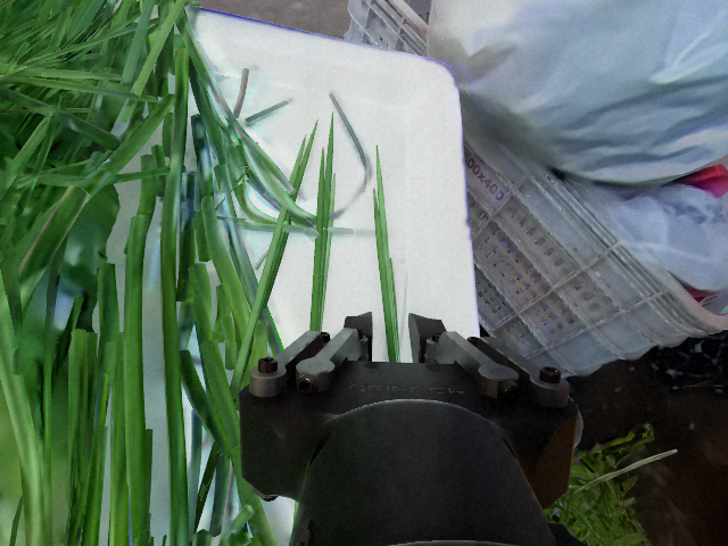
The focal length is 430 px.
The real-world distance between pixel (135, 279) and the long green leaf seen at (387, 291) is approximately 13.1 cm.
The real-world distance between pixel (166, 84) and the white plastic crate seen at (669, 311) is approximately 48.1 cm.
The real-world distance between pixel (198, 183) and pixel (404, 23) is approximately 39.3 cm.
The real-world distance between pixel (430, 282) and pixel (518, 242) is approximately 34.6 cm.
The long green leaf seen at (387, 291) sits 24.5 cm from the camera.
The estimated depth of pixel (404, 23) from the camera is 51.9 cm.
